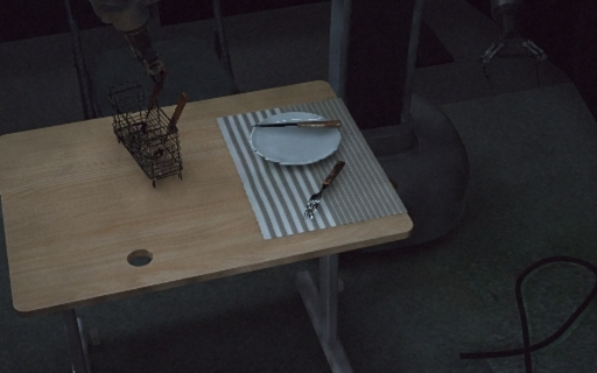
Q: Where along the depth axis is the brown wooden handled knife located at x=334, y=122, counting from the camera? Spell it out.
A: two hundred thirty-four centimetres
Q: Where along the depth axis is point x=26, y=307, counting from the camera? Spell it out.
A: one hundred ninety-four centimetres
Q: Where along the depth axis is the black wire cutlery basket located at x=131, y=149, counting from the camera? Spell it out.
A: two hundred twenty-eight centimetres
Q: Where along the depth axis is the white round plate located at x=279, y=149, counting from the camera? Spell it out.
A: two hundred thirty-one centimetres
Q: Where along the depth axis is the dark brown handled fork located at x=337, y=166, counting from the camera? Spell it out.
A: two hundred twenty-four centimetres
Q: Where along the depth axis is point x=27, y=272, counting from the camera? Spell it out.
A: two hundred one centimetres
Q: For point x=534, y=57 and point x=556, y=61, which is farther from the camera?
A: point x=556, y=61
Q: Where along the depth axis is point x=533, y=14, counting from the camera? Spell it out.
A: three hundred forty-two centimetres
